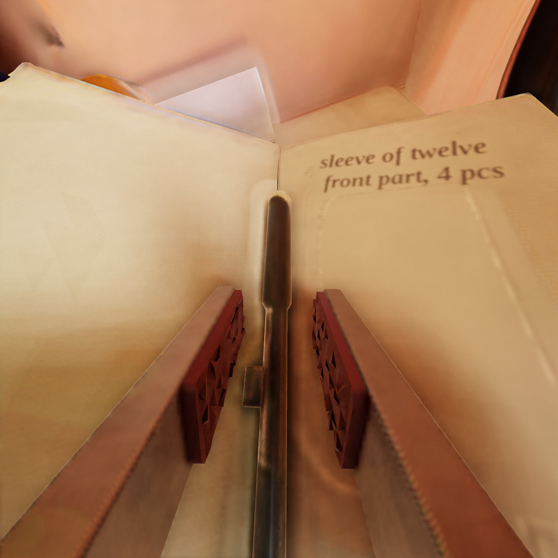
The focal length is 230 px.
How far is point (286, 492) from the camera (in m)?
0.07
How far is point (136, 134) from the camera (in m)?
0.12
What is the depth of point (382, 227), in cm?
10.5
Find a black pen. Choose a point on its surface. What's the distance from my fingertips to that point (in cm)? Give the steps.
Where the fingertips would meet: at (278, 315), depth ≈ 7.4 cm
Black pen: at (272, 373), depth ≈ 7.6 cm
Forward = object depth - fingertip depth = 7.6 - 7.4 = 0.2 cm
Right of the fingertips ≈ -0.2 cm
Down from the fingertips ≈ 1.9 cm
Distance = √(forward² + right² + down²) = √(0.2² + (-0.2)² + 1.9²) = 1.9 cm
